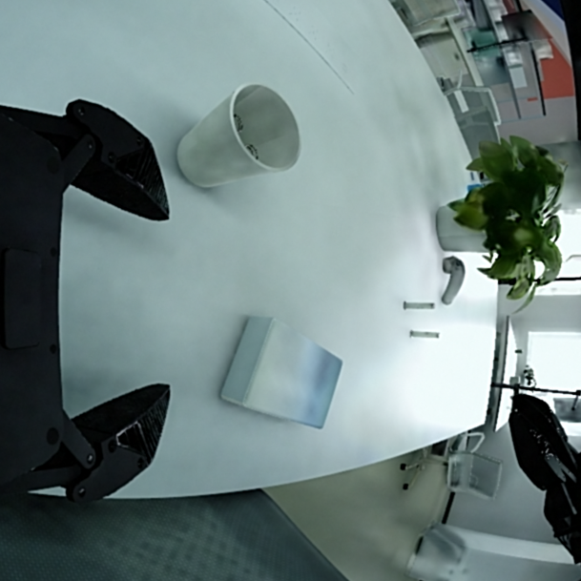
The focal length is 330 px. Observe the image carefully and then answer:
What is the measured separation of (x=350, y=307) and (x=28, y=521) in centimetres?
41.7

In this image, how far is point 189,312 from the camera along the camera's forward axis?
0.255 metres

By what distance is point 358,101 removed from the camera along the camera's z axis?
1.562ft

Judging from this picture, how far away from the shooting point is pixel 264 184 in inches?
12.52

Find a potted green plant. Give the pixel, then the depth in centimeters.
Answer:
[460, 230], 69.5 centimeters

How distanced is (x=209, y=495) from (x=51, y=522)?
15.6 centimetres

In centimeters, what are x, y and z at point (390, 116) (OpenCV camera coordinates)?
(20.0, -34.2, 57.4)

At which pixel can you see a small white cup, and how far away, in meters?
(224, 147), 0.199 meters

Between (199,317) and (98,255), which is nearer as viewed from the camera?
(98,255)

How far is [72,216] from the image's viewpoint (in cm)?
18.3

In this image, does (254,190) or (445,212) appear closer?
(254,190)

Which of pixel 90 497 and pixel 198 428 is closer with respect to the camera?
pixel 90 497

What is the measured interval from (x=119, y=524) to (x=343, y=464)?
1.066 feet

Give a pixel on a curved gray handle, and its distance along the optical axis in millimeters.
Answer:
[455, 272], 747 millimeters

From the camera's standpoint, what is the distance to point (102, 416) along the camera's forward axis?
0.120 metres

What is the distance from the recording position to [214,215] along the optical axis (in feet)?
0.896

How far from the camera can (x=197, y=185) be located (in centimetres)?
26.0

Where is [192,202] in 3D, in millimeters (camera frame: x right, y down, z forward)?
(-80, -72, 256)

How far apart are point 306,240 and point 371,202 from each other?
179 mm

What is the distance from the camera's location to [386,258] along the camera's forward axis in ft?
1.708
